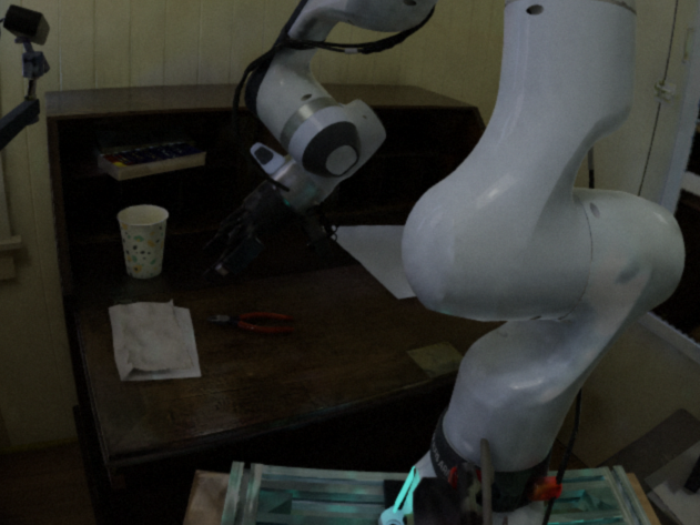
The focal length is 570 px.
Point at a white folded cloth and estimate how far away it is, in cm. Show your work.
Position in the image: (142, 326)
Opposite edges: (113, 346), (194, 336)
Apparent size = √((194 − 113)² + (346 − 336)²) = 82 px
Physical size ≈ 12.1 cm
Depth = focal length × physical size / apparent size = 570 × 12.1 / 82 = 84.1 cm
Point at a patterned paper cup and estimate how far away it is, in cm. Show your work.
Position in the image: (145, 235)
Opposite edges: (142, 205), (142, 278)
Apparent size = 278 − 205 = 73 px
Physical size ≈ 13.0 cm
Depth = focal length × physical size / apparent size = 570 × 13.0 / 73 = 101.5 cm
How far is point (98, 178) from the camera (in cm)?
129.2
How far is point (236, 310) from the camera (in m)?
0.903
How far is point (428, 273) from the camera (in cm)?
38.7
